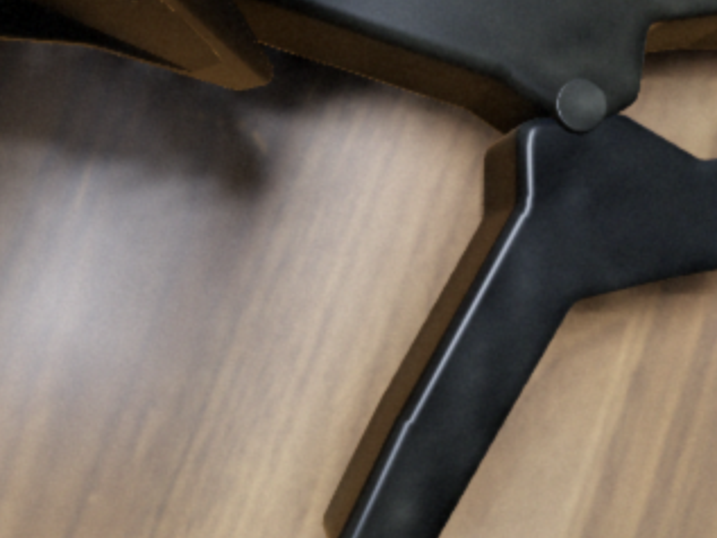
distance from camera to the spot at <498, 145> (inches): 5
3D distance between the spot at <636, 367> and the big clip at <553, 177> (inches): 2
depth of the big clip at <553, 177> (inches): 5
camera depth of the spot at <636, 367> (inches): 6
